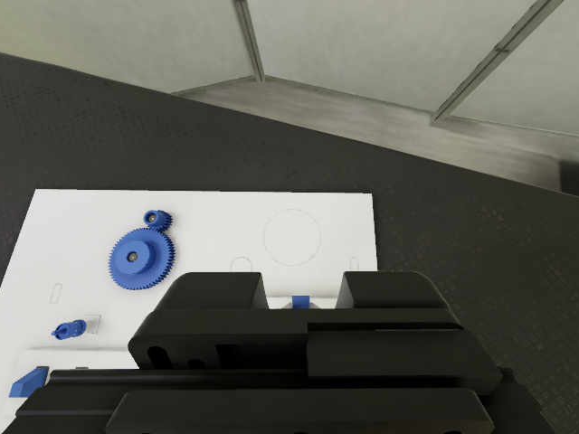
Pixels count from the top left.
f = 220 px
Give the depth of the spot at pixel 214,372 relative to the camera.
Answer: Measured from the camera, the spot at pixel 214,372 is 4.0 centimeters away.
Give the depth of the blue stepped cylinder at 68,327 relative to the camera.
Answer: Measured from the camera, the blue stepped cylinder at 68,327 is 20.6 centimeters away.
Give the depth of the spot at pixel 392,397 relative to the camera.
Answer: Measured from the camera, the spot at pixel 392,397 is 2.9 centimeters away.
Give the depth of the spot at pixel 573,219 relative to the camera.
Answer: Measured from the camera, the spot at pixel 573,219 is 23.3 centimeters away.
